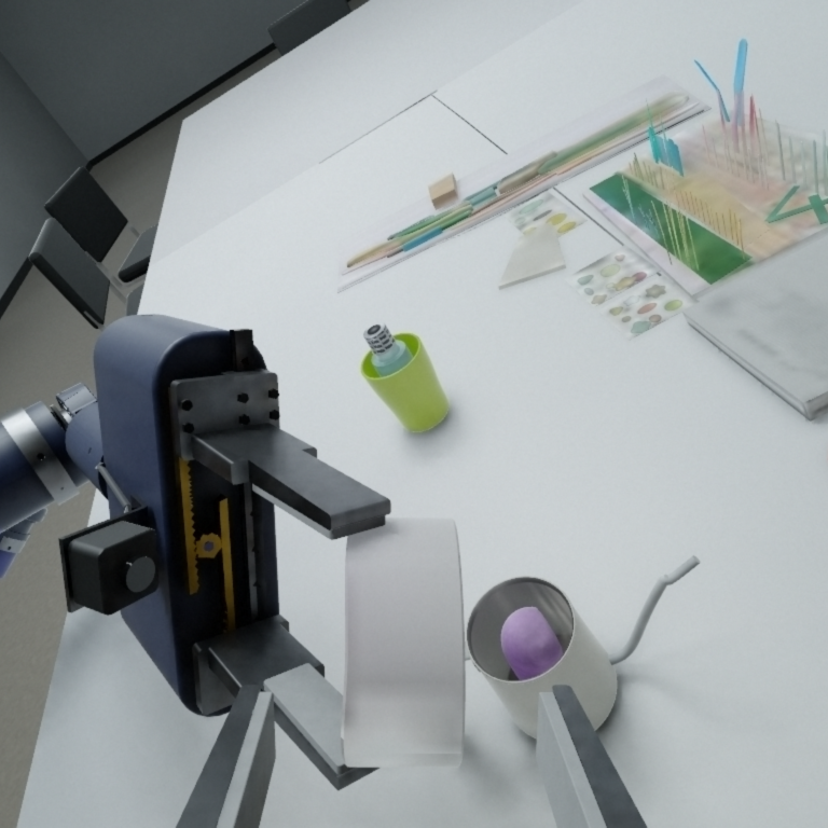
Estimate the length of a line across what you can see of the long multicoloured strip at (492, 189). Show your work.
Real size ≈ 59.0 cm
Opposite edges: (338, 268), (687, 91)
Size in pixels = √((687 - 338)² + (268 - 91)²) = 391 px
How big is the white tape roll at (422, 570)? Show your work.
Real size ≈ 6.1 cm
Opposite edges: (403, 517), (403, 767)
Size in pixels = 767 - 517 = 250 px
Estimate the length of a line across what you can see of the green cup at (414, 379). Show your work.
Real size ≈ 6.6 cm
Opposite edges: (381, 400), (434, 368)
Size in pixels = √((434 - 381)² + (400 - 368)²) = 62 px
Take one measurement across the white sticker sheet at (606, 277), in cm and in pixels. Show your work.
Real size ≈ 8.2 cm
Opposite edges: (578, 293), (643, 257)
Size in pixels = √((643 - 578)² + (293 - 257)²) = 74 px
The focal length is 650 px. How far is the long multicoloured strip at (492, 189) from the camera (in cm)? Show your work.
Distance = focal length × real size / size in pixels = 650 × 59.0 / 391 = 98.1 cm
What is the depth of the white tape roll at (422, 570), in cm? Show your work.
Distance = focal length × real size / size in pixels = 650 × 6.1 / 250 = 15.9 cm
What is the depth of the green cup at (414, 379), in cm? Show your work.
Distance = focal length × real size / size in pixels = 650 × 6.6 / 62 = 69.2 cm
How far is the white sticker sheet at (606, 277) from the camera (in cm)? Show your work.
Distance = focal length × real size / size in pixels = 650 × 8.2 / 74 = 72.0 cm
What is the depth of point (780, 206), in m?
0.692
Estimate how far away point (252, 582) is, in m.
0.260
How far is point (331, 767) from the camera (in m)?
0.184
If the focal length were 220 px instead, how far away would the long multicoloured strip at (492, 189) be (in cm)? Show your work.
Distance = focal length × real size / size in pixels = 220 × 59.0 / 391 = 33.2 cm
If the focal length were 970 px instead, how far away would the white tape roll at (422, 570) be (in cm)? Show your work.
Distance = focal length × real size / size in pixels = 970 × 6.1 / 250 = 23.7 cm
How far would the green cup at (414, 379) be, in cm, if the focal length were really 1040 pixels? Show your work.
Distance = focal length × real size / size in pixels = 1040 × 6.6 / 62 = 110.7 cm
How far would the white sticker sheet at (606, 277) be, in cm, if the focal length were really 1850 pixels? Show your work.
Distance = focal length × real size / size in pixels = 1850 × 8.2 / 74 = 205.0 cm
